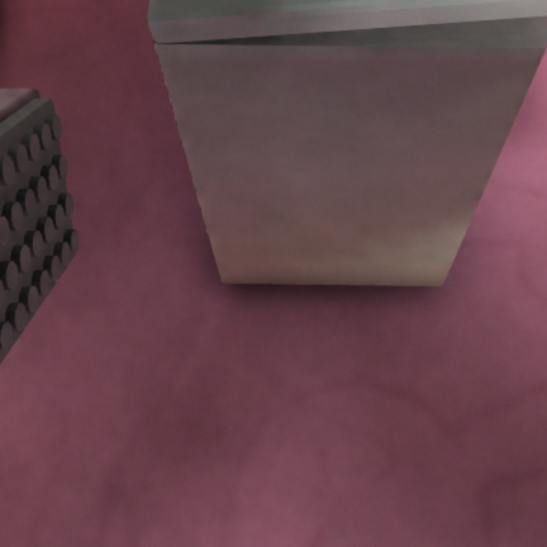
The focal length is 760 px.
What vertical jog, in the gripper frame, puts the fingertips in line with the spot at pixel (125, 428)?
Down by 6.9 centimetres.

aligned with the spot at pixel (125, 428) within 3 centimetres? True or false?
False.

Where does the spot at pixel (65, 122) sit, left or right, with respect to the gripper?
Left.

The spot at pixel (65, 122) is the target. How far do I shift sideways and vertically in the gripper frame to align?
Left by 6.7 centimetres / down by 1.9 centimetres.

